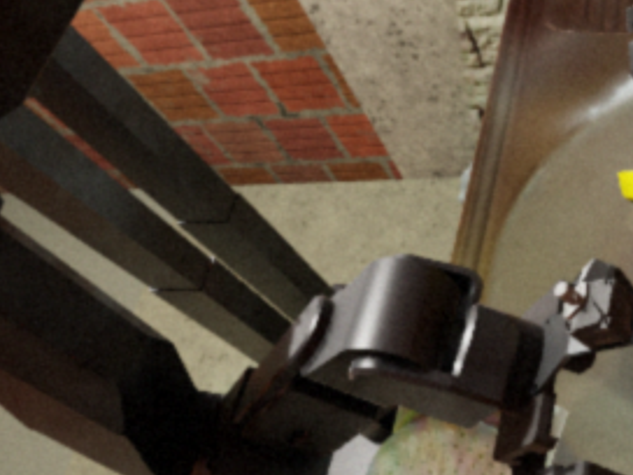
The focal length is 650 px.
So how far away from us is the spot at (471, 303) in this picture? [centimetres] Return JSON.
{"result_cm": 34.8}
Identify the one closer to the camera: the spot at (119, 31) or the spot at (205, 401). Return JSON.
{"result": "spot at (205, 401)"}
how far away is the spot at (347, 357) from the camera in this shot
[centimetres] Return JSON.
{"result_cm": 35.3}
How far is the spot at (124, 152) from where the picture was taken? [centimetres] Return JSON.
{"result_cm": 77.7}
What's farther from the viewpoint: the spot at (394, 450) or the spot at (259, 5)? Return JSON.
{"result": "spot at (259, 5)"}
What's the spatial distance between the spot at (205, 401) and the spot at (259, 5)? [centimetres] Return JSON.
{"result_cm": 119.6}
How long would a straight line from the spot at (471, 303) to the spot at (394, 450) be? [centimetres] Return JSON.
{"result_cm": 16.6}
